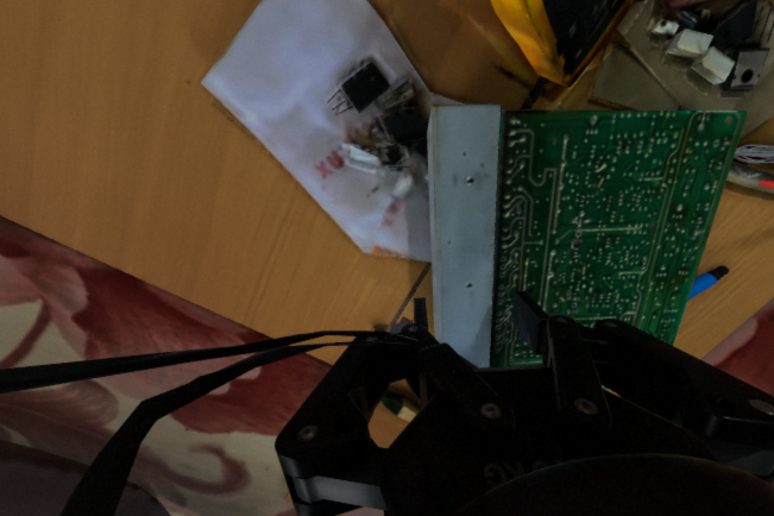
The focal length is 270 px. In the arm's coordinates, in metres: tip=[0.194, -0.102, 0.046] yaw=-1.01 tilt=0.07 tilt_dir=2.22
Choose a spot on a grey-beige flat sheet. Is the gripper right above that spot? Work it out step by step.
Grey-beige flat sheet: at (642, 75)
Spot straight below the gripper: (464, 292)
Gap right in the image ≈ 0.146 m
Gap up in the image ≈ 0.147 m
Image right, in the arm's axes = (cos(yaw), sin(yaw)) = (cos(-1.01), sin(-1.01)) = (0.532, -0.847)
Image up, in the arm's axes = (-sin(yaw), cos(yaw)) = (0.847, 0.532)
Move = gap right * image right + gap up * image up = 0.146 * (0.532, -0.847) + 0.147 * (0.847, 0.532) = (0.202, -0.045) m
Goal = tip + move = (0.194, -0.102) + (0.202, -0.045) = (0.396, -0.147) m
Distance to move = sqrt(0.202^2 + (-0.045)^2) = 0.207 m
Lined up (within 0.02 m)? 0.207 >= 0.02, so no
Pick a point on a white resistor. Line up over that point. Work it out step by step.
White resistor: at (718, 65)
Spot straight below the gripper: (464, 292)
Gap right in the image ≈ 0.193 m
Gap up in the image ≈ 0.147 m
Image right, in the arm's axes = (cos(yaw), sin(yaw)) = (cos(-1.01), sin(-1.01)) = (0.532, -0.847)
Image up, in the arm's axes = (-sin(yaw), cos(yaw)) = (0.847, 0.532)
Move = gap right * image right + gap up * image up = 0.193 * (0.532, -0.847) + 0.147 * (0.847, 0.532) = (0.227, -0.085) m
Goal = tip + move = (0.194, -0.102) + (0.227, -0.085) = (0.421, -0.187) m
Distance to move = sqrt(0.227^2 + (-0.085)^2) = 0.242 m
Already lined up (within 0.02 m)? 0.242 >= 0.02, so no
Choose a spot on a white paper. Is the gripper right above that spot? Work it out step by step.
White paper: at (309, 13)
Spot straight below the gripper: (464, 292)
Gap right in the image ≈ -0.110 m
Gap up in the image ≈ 0.199 m
Image right, in the arm's axes = (cos(yaw), sin(yaw)) = (cos(-1.01), sin(-1.01)) = (0.532, -0.847)
Image up, in the arm's axes = (-sin(yaw), cos(yaw)) = (0.847, 0.532)
Move = gap right * image right + gap up * image up = -0.110 * (0.532, -0.847) + 0.199 * (0.847, 0.532) = (0.110, 0.199) m
Goal = tip + move = (0.194, -0.102) + (0.110, 0.199) = (0.304, 0.097) m
Distance to move = sqrt(0.110^2 + 0.199^2) = 0.227 m
Lined up (within 0.02 m)? 0.227 >= 0.02, so no
